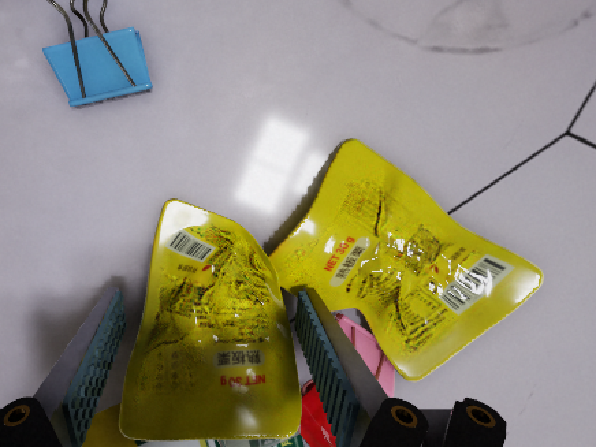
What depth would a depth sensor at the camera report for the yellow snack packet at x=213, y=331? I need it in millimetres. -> 143 mm.
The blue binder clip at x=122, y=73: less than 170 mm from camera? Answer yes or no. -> yes
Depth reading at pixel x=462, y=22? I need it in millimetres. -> Around 176 mm.
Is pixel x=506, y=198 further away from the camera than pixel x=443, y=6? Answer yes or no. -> yes
